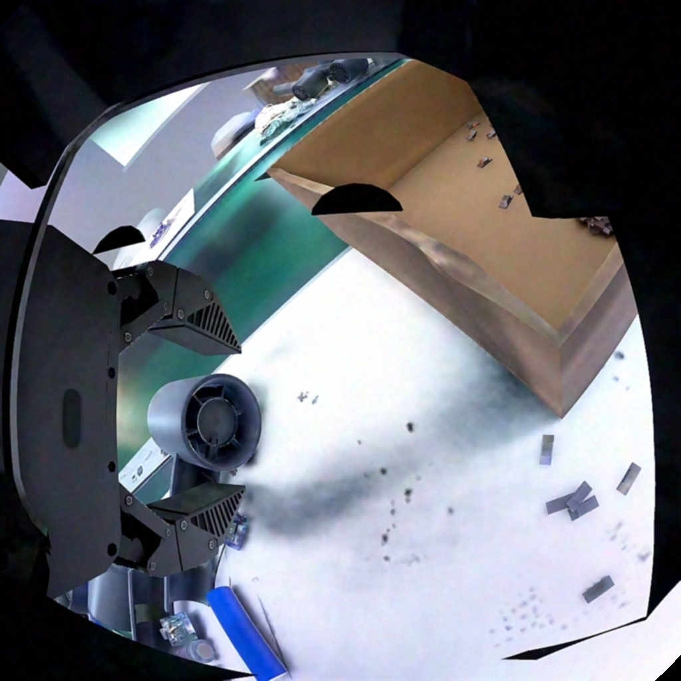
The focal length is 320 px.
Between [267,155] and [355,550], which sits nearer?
[355,550]

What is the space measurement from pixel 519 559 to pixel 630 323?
0.370ft

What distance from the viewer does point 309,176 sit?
208 millimetres

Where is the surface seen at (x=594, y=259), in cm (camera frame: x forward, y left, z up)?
(12.5, -13.2, 4.2)

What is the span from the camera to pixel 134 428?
343 millimetres

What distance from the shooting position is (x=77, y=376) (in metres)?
0.056

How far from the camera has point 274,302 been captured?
278 mm

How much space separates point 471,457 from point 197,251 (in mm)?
496

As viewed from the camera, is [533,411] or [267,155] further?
[267,155]

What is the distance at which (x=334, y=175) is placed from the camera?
0.710 feet

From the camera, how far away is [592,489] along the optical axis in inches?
3.56

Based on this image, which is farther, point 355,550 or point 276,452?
point 276,452

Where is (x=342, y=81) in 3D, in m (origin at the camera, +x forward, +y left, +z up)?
(0.510, -0.003, 0.536)

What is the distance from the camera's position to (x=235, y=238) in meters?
0.403

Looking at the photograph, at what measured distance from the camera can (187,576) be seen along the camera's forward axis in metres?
0.164

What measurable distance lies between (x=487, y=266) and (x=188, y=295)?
0.156 m

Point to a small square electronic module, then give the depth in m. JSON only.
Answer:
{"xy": [177, 625], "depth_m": 0.142}

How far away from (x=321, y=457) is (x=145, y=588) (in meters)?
0.181
